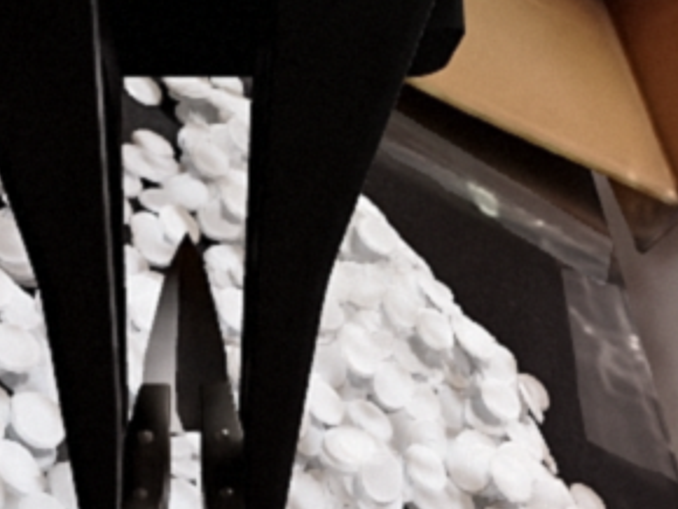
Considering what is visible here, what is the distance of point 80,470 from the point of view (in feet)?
0.419

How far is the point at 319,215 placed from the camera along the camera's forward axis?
12.6 cm

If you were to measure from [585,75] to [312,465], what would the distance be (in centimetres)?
30.7

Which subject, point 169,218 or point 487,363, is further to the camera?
point 487,363

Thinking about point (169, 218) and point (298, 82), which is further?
point (169, 218)

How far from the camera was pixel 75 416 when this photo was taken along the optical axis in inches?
4.98

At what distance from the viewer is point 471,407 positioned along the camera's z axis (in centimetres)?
38.3

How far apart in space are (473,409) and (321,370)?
5.9cm

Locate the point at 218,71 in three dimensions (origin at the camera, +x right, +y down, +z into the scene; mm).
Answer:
(-19, -29, 184)

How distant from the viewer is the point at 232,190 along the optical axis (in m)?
0.385

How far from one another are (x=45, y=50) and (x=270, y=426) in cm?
4.8

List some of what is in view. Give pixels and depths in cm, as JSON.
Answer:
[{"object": "thread snips", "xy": [167, 388], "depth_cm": 14.8}, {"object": "white discs", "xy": [379, 349], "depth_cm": 36.4}]

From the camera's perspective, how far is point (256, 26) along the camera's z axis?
0.168 metres

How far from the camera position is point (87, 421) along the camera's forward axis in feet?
0.416

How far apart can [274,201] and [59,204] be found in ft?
0.076

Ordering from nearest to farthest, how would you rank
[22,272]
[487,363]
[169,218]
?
[22,272], [169,218], [487,363]

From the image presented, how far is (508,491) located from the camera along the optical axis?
1.190 feet

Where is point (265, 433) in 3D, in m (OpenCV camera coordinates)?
(-0.008, 0.020, 0.129)
